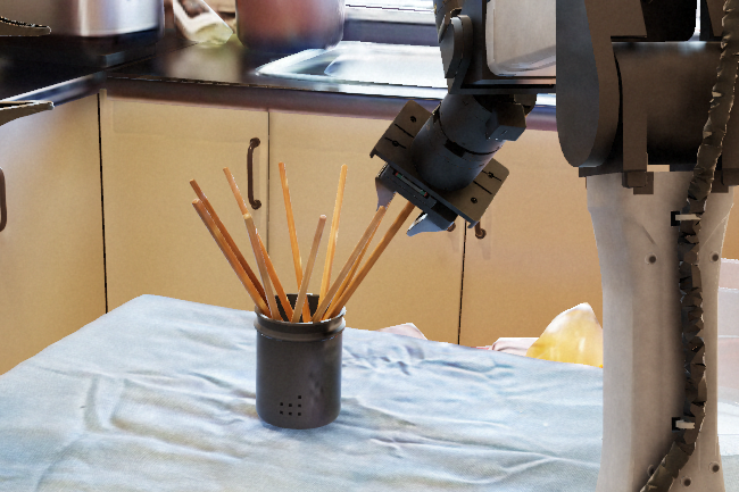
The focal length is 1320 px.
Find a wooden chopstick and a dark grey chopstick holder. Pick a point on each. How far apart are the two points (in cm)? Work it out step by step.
Wooden chopstick: at (385, 239), depth ≈ 112.5 cm
Dark grey chopstick holder: at (312, 353), depth ≈ 114.3 cm
Gap across the image ≈ 11.6 cm
Depth gap = 114.3 − 112.5 = 1.8 cm
Total distance = √(gap across the image² + depth gap²) = √(11.6² + 1.8²) = 11.7 cm
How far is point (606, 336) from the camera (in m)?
0.693
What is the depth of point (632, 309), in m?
0.660
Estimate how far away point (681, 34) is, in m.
0.706
